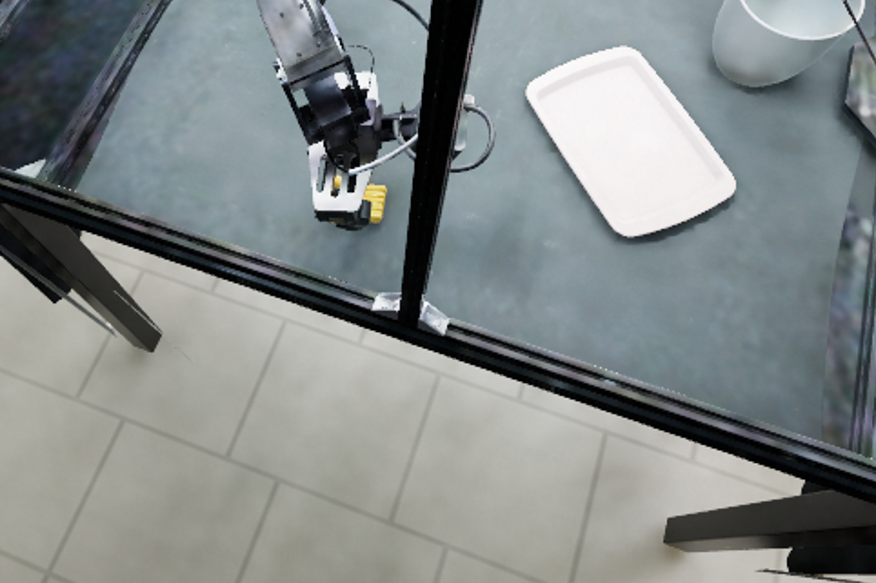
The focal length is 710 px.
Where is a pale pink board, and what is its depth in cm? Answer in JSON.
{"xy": [617, 151], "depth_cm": 78.4}
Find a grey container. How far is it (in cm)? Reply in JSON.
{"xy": [766, 8], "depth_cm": 81.5}
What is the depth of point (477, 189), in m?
0.775
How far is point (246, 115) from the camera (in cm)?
82.6
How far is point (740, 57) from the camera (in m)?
0.762
